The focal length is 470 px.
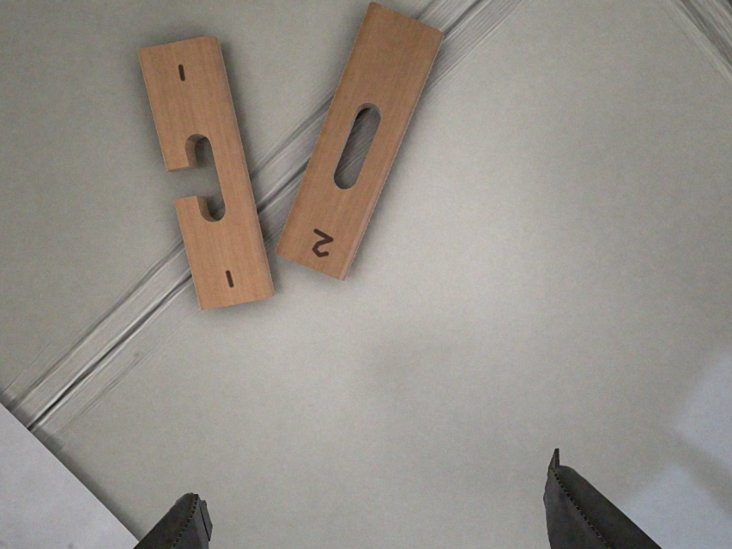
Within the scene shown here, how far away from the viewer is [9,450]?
0.191 m

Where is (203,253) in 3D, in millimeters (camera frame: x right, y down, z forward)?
(-58, -8, 172)

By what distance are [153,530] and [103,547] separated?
0.149m

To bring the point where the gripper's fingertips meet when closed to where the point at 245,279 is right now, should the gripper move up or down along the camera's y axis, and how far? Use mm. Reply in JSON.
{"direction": "up", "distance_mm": 44}

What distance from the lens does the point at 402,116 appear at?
0.163 m

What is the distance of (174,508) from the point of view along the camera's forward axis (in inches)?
3.50

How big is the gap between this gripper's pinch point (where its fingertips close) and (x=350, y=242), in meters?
0.094

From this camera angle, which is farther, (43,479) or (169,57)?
(43,479)

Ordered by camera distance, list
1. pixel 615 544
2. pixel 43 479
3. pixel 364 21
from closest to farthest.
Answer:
pixel 615 544, pixel 364 21, pixel 43 479

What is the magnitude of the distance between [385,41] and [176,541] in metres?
0.152

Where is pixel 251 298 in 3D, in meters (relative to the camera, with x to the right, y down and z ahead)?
(-0.042, 0.008, 0.174)

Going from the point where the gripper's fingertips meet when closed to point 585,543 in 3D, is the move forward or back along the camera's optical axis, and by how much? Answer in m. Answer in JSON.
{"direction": "back", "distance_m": 0.019}

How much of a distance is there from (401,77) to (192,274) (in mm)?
102

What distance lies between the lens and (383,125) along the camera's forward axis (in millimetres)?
164

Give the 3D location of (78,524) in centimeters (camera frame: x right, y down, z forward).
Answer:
(-11.6, 10.1, 19.5)

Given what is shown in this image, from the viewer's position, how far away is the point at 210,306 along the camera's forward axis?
0.574ft

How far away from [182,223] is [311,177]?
0.162ft

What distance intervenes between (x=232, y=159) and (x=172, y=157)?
21 mm

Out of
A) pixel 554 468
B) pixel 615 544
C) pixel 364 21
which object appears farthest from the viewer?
pixel 364 21

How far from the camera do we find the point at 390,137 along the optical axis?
0.164 m

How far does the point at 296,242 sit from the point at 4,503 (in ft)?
0.527

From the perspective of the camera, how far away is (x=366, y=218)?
0.555 ft

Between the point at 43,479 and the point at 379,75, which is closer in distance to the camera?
the point at 379,75

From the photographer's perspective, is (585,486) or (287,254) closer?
(585,486)

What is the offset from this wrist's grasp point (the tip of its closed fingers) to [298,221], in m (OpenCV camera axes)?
(-0.027, -0.065, 0.073)

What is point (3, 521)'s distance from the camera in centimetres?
19.6

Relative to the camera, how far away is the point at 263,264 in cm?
17.3
